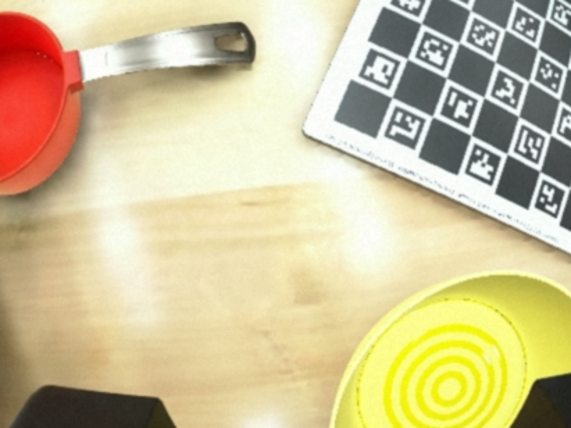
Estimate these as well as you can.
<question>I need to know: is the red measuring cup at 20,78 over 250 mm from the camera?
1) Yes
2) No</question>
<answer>2) No</answer>
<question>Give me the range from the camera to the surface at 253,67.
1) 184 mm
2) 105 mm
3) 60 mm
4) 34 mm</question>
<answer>1) 184 mm</answer>
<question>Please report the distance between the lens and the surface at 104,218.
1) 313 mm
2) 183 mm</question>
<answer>2) 183 mm</answer>
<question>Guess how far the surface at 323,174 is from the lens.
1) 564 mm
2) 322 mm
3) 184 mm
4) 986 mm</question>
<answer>3) 184 mm</answer>
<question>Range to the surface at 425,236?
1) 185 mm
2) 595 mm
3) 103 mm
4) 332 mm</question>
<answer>1) 185 mm</answer>
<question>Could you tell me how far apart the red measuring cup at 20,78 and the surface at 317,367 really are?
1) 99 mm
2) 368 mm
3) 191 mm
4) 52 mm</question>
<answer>3) 191 mm</answer>
